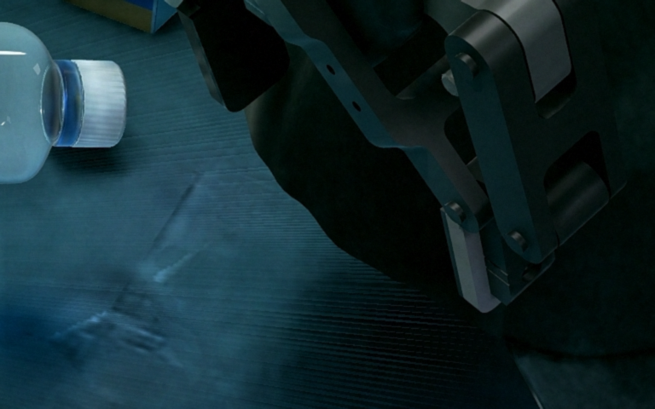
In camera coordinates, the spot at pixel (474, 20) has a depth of 10 inches.
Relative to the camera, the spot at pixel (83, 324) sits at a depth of 19 inches.
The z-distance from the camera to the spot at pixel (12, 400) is 18 inches.
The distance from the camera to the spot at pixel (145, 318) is 20 inches.
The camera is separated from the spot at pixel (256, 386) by 19 inches.
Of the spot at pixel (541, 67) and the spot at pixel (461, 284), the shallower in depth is the spot at pixel (541, 67).
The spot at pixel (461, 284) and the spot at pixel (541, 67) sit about 3 inches from each other.
